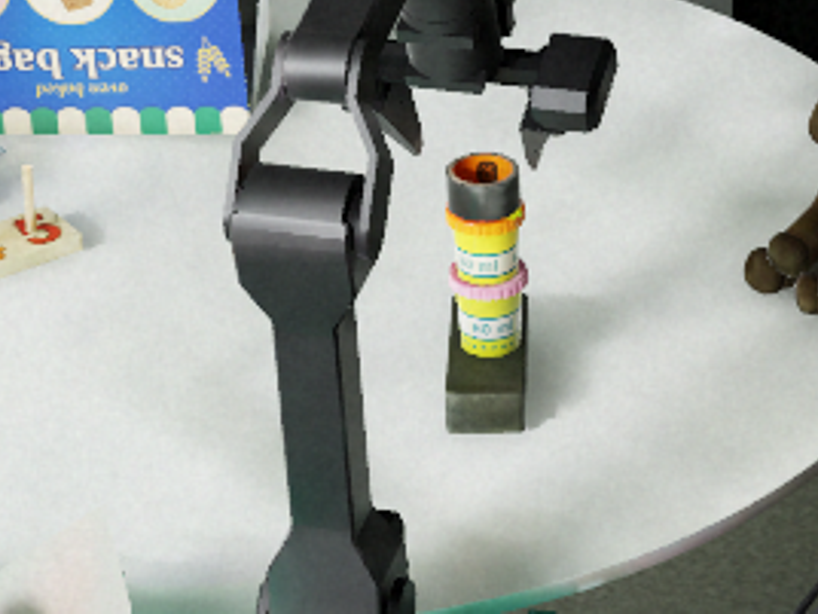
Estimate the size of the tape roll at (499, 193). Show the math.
True size ≈ 4.7 cm
Opposite edges: (446, 187), (521, 187)
Size in the image = 521 - 446 = 75 px
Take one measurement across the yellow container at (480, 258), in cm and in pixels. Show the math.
True size ≈ 4.1 cm
Opposite edges: (454, 256), (518, 256)
Size in the image = 518 - 454 = 64 px
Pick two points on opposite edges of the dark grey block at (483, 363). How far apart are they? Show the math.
True size ≈ 5.2 cm
Opposite edges: (446, 363), (527, 363)
Size in the image = 527 - 446 = 81 px
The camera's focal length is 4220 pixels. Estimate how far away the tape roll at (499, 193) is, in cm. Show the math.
Distance from the camera = focal length · true size / size in the image = 4220 · 4.7 / 75 = 264.5 cm
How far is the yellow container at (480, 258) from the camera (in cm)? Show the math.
Distance from the camera = focal length · true size / size in the image = 4220 · 4.1 / 64 = 270.3 cm
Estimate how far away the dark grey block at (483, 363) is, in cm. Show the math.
Distance from the camera = focal length · true size / size in the image = 4220 · 5.2 / 81 = 270.9 cm
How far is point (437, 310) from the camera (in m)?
2.81
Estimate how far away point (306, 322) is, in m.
2.32
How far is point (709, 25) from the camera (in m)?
3.15
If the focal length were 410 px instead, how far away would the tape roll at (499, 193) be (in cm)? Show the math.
Distance from the camera = focal length · true size / size in the image = 410 · 4.7 / 75 = 25.7 cm
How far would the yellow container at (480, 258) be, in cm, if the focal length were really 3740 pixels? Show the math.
Distance from the camera = focal length · true size / size in the image = 3740 · 4.1 / 64 = 239.6 cm
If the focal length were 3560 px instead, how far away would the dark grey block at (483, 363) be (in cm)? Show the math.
Distance from the camera = focal length · true size / size in the image = 3560 · 5.2 / 81 = 228.5 cm
